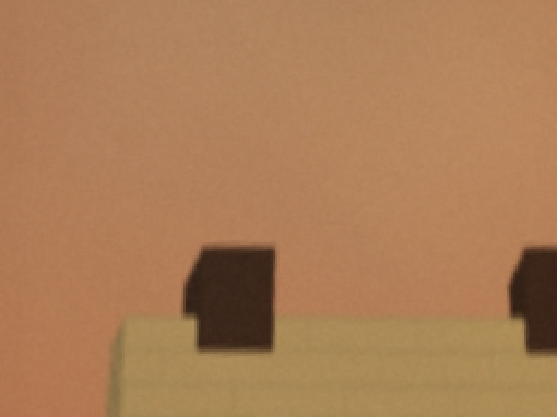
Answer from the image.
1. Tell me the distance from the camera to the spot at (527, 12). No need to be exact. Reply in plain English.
Along the camera's viewing axis, the spot at (527, 12) is 0.11 m out.
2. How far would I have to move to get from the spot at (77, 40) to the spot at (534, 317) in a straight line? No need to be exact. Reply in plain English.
The actual distance between the spot at (77, 40) and the spot at (534, 317) is close to 0.05 m.
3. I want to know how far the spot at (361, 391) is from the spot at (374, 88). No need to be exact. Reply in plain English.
The real-world distance between the spot at (361, 391) and the spot at (374, 88) is approximately 0.03 m.
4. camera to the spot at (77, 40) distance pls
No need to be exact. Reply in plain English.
The spot at (77, 40) is at a depth of 0.12 m.
